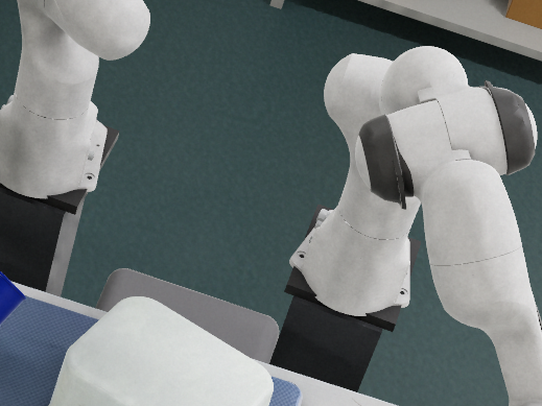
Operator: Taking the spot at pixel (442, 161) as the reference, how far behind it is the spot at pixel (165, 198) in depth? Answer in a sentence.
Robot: The front-to-back separation from the spot at pixel (442, 161) back to the spot at pixel (165, 198) is 1.83 meters.
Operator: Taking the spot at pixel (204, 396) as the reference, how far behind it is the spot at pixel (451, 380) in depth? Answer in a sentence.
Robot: The front-to-back separation from the spot at pixel (204, 396) back to the spot at pixel (451, 380) is 1.46 meters.
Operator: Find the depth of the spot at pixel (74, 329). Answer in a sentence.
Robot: The camera is separated from the spot at pixel (74, 329) by 2.58 meters.
